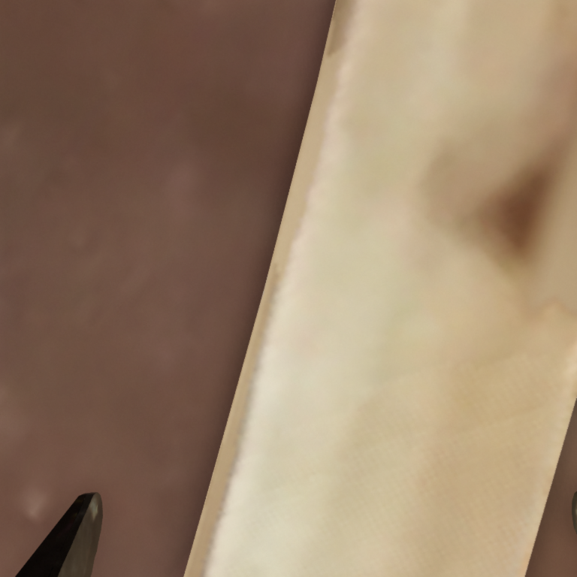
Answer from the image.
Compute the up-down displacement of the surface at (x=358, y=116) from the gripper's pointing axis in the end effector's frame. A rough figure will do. 2 inches up
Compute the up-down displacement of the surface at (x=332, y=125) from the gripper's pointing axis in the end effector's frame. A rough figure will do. 2 inches up
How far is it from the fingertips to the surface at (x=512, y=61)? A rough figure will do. 3 inches
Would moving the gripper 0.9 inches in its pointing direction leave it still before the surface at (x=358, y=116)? yep
